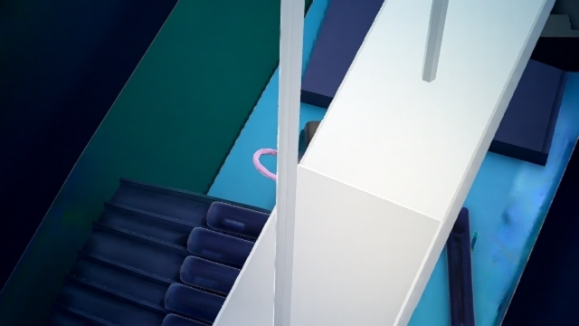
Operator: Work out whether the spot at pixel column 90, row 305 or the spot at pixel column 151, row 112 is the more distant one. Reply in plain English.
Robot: It would be the spot at pixel column 151, row 112.
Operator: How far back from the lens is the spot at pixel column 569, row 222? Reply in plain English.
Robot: Roughly 3.08 meters from the viewpoint.
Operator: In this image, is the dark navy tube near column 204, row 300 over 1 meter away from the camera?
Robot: Yes
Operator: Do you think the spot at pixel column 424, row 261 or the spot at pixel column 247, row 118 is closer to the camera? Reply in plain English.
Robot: The closer one is the spot at pixel column 424, row 261.
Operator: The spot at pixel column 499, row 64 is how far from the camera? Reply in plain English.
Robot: About 0.86 meters.
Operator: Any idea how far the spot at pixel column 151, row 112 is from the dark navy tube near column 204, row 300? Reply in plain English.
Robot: Best guess: 0.55 meters.
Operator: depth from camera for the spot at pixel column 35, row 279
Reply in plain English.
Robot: The spot at pixel column 35, row 279 sits about 2.16 meters away.
